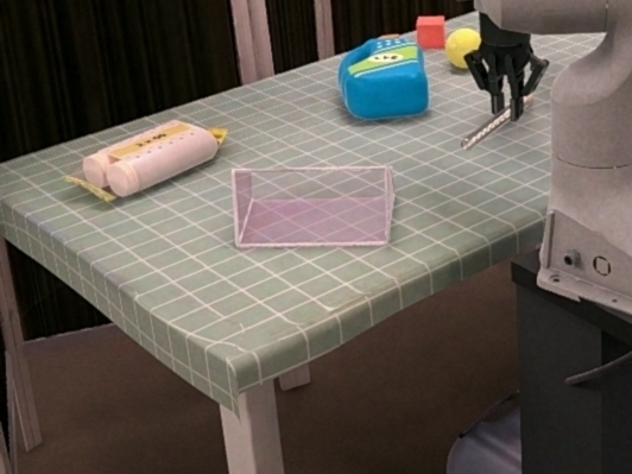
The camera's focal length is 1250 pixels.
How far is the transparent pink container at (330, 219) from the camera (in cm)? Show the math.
Real size ≈ 20.5 cm
Edges: (232, 208), (392, 205)
Apparent size = √((392 − 232)² + (208 − 205)²) = 160 px
Distance = focal length × real size ÷ apparent size = 1250 × 20.5 ÷ 160 = 160.2 cm
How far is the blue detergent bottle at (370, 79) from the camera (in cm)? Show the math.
Real size ≈ 14.1 cm
Edges: (338, 83), (426, 74)
Apparent size = √((426 − 338)² + (83 − 74)²) = 88 px
Distance = focal length × real size ÷ apparent size = 1250 × 14.1 ÷ 88 = 200.3 cm
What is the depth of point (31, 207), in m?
1.691
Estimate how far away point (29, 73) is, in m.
2.168
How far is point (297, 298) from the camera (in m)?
1.434
